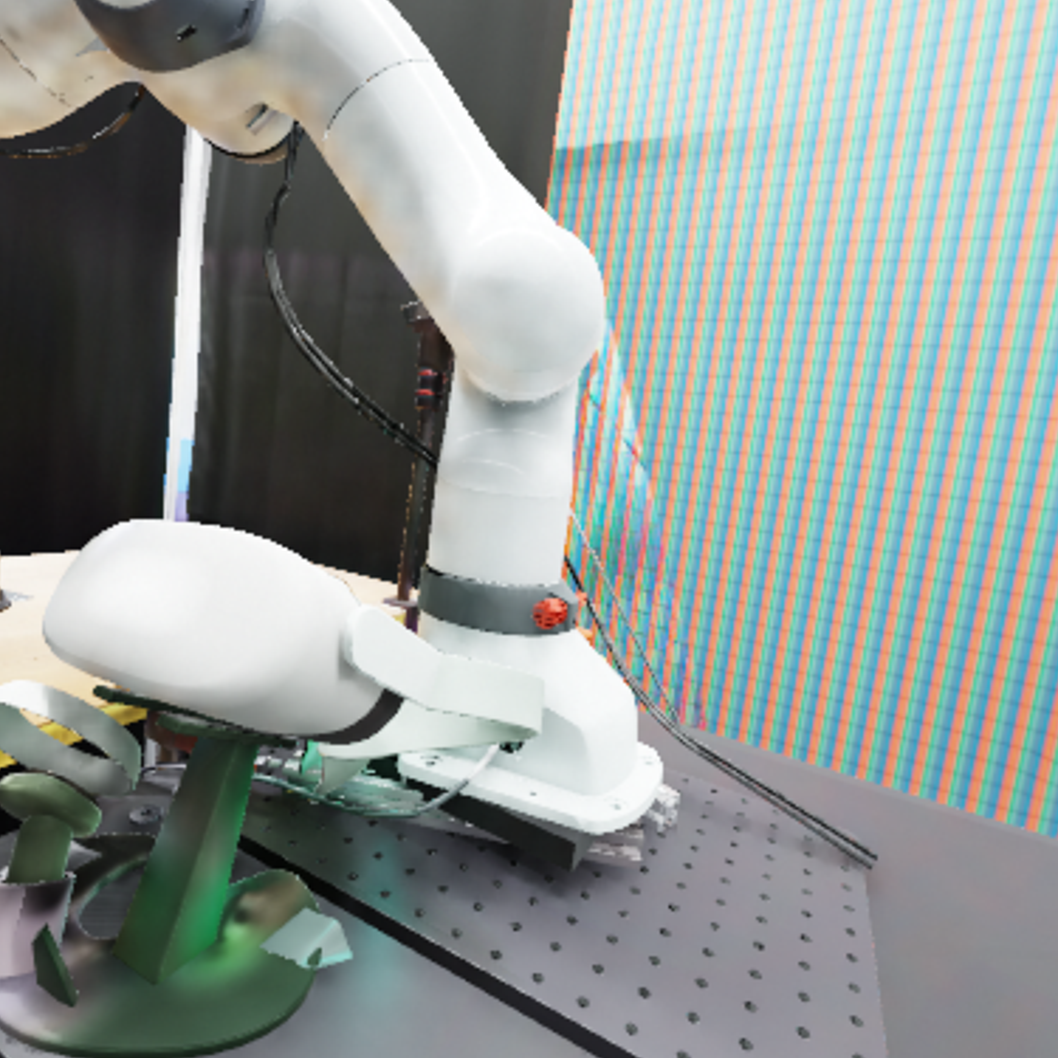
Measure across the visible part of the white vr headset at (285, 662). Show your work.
Actual size ≈ 23.4 cm
Endpoints: (76, 558), (453, 747)
Size in the image = √((453 - 76)² + (747 - 558)²) = 422 px
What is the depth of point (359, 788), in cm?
45.1
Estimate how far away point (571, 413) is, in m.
0.527
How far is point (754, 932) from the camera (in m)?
0.386
